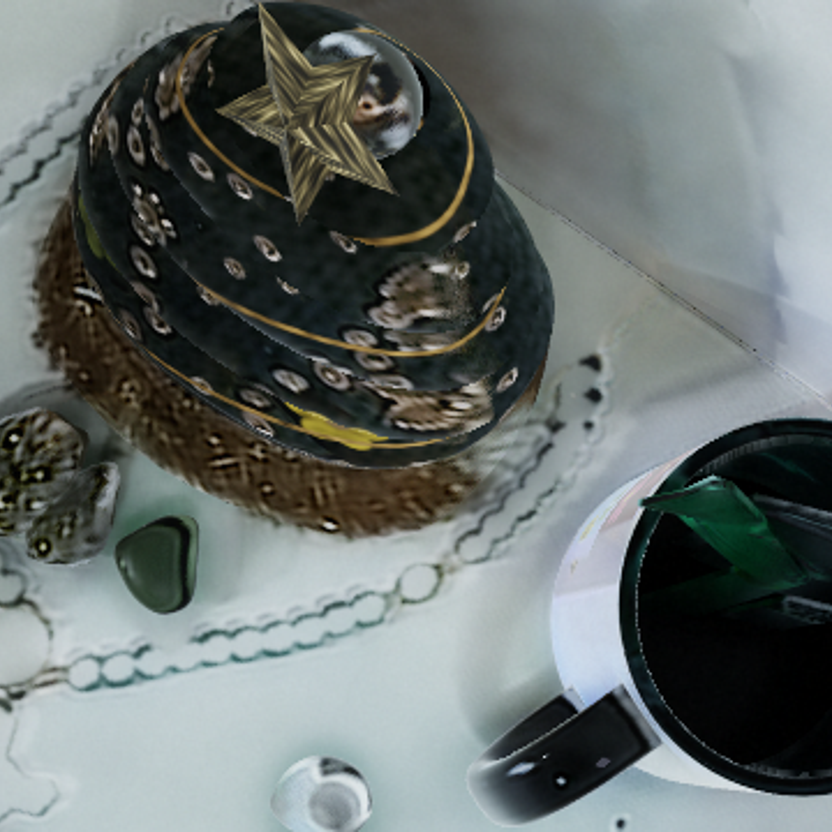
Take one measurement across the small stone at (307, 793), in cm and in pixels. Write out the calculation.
True size ≈ 2.4 cm
Endpoints: (272, 793), (372, 793)
Size in the image = 372 - 272 = 100 px
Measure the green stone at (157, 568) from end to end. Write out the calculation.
True size ≈ 2.3 cm
Endpoints: (157, 517), (157, 614)
Size in the image = 614 - 517 = 97 px
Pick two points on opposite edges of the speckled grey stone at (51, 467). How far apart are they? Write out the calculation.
True size ≈ 3.0 cm
Endpoints: (15, 535), (75, 425)
Size in the image = √((75 - 15)² + (535 - 425)²) = 125 px
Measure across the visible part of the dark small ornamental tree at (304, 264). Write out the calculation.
True size ≈ 11.3 cm
Endpoints: (71, 182), (547, 350)
Size in the image = √((547 - 71)² + (350 - 182)²) = 505 px
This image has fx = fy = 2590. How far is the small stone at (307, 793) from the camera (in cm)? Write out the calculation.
Distance = focal length × true size / size in the image = 2590 × 2.4 / 100 = 62.2 cm
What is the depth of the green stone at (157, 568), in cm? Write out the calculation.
Distance = focal length × true size / size in the image = 2590 × 2.3 / 97 = 61.4 cm
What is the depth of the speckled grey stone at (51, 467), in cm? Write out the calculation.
Distance = focal length × true size / size in the image = 2590 × 3.0 / 125 = 62.2 cm
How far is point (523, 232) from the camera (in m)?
0.565
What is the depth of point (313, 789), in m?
0.624
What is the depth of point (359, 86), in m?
0.428
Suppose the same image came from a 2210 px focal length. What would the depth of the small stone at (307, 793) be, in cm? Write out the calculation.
Distance = focal length × true size / size in the image = 2210 × 2.4 / 100 = 53.0 cm
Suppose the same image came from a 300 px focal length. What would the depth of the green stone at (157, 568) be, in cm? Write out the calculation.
Distance = focal length × true size / size in the image = 300 × 2.3 / 97 = 7.1 cm
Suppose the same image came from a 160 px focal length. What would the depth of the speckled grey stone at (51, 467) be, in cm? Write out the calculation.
Distance = focal length × true size / size in the image = 160 × 3.0 / 125 = 3.8 cm
